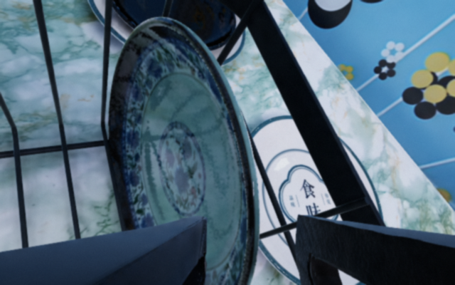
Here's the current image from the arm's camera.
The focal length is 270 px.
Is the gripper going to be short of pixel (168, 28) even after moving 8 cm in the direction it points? no
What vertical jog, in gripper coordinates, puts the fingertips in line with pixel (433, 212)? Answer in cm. down 11.5
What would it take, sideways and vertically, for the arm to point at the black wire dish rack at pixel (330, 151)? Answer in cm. right 3.2, up 2.3
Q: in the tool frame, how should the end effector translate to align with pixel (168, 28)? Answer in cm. left 3.2, up 7.1
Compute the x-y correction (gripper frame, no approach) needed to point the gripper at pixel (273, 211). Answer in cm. right 3.6, down 6.4
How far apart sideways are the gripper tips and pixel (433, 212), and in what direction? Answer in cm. right 27.6
